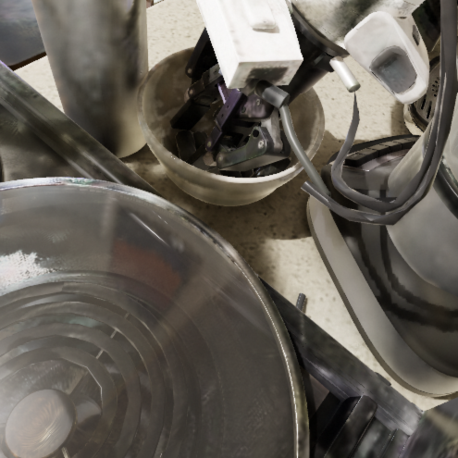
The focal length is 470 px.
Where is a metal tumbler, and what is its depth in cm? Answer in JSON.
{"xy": [104, 41], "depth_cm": 32.6}
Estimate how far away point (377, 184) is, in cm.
33.9
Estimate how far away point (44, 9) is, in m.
0.31
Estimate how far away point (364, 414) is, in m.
0.28
